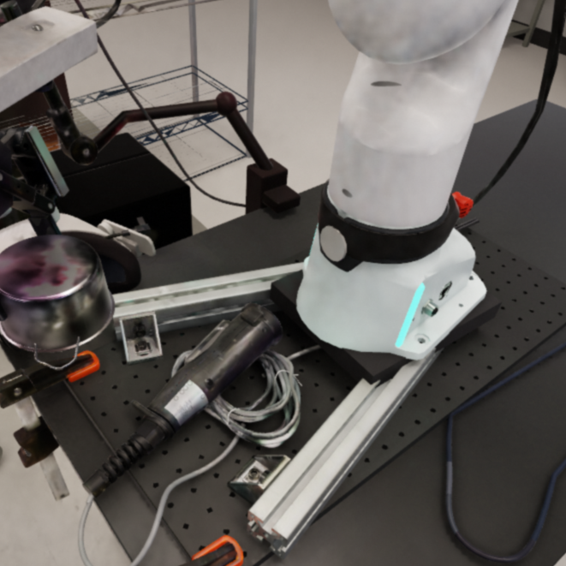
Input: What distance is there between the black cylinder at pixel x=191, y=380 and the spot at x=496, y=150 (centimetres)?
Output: 81.8 centimetres.
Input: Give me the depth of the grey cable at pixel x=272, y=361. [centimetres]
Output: 58.2 centimetres.
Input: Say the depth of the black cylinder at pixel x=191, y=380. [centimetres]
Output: 52.9 centimetres.
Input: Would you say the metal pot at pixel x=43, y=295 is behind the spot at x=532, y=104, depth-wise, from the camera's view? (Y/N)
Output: N.
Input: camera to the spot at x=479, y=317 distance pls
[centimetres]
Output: 62.8 centimetres.
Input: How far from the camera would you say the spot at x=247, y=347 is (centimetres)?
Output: 55.8 centimetres.
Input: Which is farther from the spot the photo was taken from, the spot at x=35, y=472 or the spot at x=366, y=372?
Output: The spot at x=35, y=472.
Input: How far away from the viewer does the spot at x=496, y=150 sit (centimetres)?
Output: 109.0 centimetres.
